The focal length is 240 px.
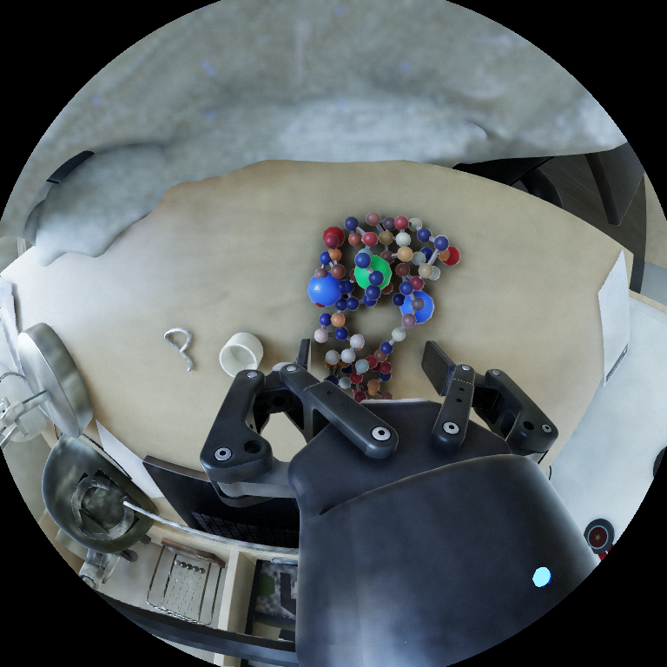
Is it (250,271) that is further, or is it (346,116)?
(250,271)

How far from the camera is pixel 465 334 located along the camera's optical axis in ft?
0.539

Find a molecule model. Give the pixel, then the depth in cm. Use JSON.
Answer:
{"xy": [378, 273], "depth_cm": 12.0}

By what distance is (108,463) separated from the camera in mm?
233

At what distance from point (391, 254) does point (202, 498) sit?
341mm

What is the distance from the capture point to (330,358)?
0.142 metres

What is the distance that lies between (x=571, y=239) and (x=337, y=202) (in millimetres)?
213

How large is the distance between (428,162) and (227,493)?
202mm

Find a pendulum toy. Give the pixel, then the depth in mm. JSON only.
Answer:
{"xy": [176, 550], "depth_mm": 328}

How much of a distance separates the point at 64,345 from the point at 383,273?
0.345 metres

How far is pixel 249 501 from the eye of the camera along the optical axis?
0.226 feet

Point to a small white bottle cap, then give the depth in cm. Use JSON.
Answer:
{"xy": [236, 354], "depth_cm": 16.3}

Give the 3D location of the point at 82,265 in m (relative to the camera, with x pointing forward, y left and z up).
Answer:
(0.128, 0.226, 0.062)

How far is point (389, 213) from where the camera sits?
0.132 metres

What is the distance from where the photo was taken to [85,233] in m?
0.104

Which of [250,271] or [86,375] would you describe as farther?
[86,375]

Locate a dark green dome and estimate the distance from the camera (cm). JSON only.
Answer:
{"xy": [115, 489], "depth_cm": 22.5}

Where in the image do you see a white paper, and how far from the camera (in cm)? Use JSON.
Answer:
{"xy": [608, 329], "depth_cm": 16.7}

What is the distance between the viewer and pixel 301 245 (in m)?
0.138

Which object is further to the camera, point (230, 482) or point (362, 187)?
point (362, 187)

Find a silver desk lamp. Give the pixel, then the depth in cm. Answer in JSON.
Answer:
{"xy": [75, 410], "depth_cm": 15.9}

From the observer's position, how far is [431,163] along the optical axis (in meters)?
0.124

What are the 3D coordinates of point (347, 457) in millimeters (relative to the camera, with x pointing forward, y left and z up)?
(70, -5, -39)
